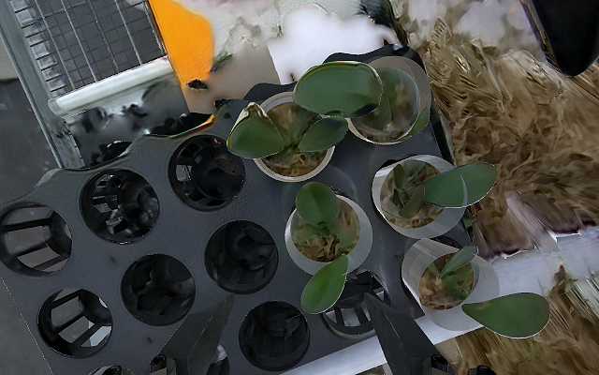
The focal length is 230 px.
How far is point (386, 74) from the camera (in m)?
0.215
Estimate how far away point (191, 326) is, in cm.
10.2
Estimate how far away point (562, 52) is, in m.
0.273
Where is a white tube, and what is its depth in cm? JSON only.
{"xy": [117, 88], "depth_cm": 29.1}
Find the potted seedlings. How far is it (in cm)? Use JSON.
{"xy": [353, 91], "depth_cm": 19.7}
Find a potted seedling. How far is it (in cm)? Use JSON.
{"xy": [319, 217], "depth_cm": 20.7}
